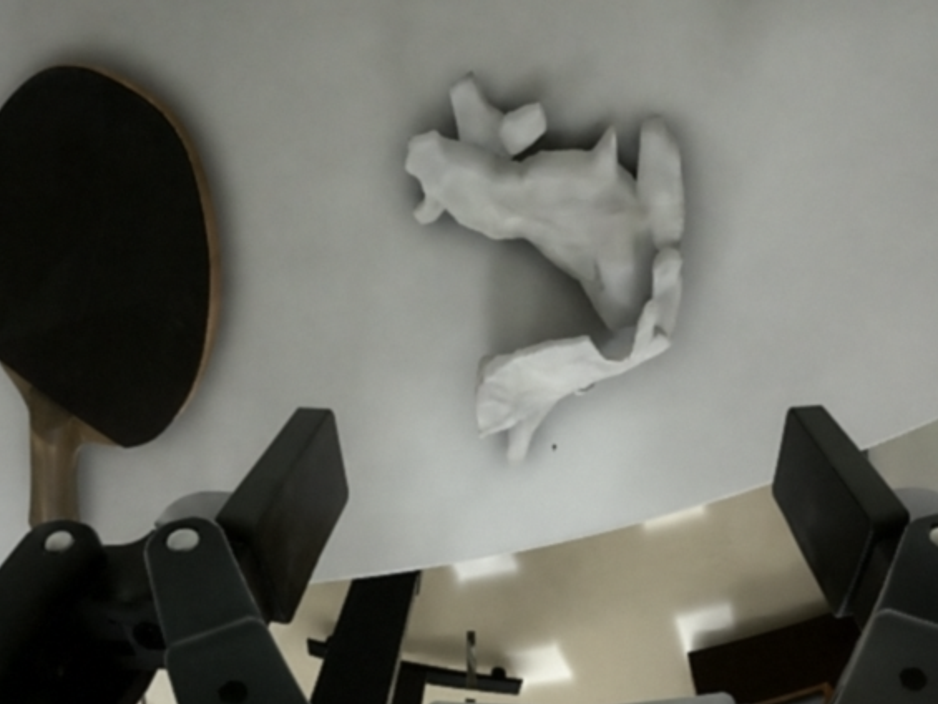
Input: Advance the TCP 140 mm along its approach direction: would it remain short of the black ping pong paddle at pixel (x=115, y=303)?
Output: No
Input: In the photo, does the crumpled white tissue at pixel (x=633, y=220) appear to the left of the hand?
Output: No
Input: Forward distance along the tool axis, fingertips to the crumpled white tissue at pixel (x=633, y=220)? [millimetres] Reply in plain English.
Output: About 72 mm along the axis.
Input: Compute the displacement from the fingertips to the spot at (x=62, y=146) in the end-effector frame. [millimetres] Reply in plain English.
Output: 193 mm left, 63 mm up and 76 mm forward, gripper frame.
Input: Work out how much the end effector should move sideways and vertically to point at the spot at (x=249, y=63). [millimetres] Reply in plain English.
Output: Move 105 mm left and 83 mm up to align with the spot at (x=249, y=63).
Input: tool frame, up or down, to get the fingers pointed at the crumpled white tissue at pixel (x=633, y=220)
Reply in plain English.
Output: In the end effector's frame, the vertical direction toward the crumpled white tissue at pixel (x=633, y=220) is up.
